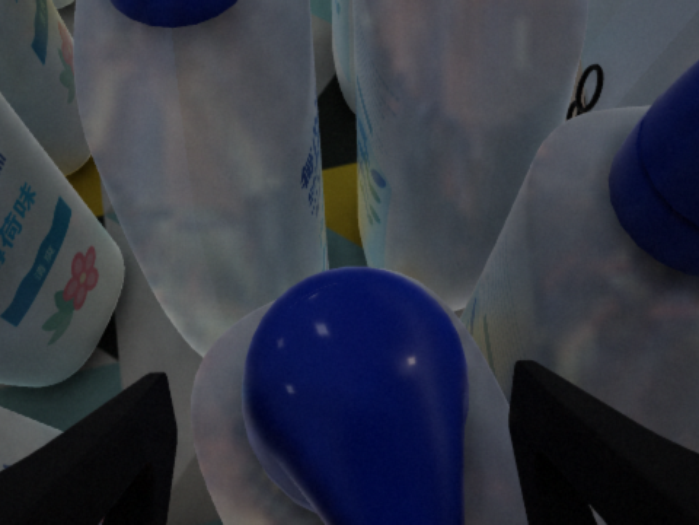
| the surface at <143, 32> fingertip range | 0.098 m |
| the surface at <412, 137> left/right of gripper | Right |
| fingers-to-surface at <412, 137> vertical offset, tool frame | Up: 0.011 m |
| remaining gripper advance to the surface at <412, 137> | 0.101 m |
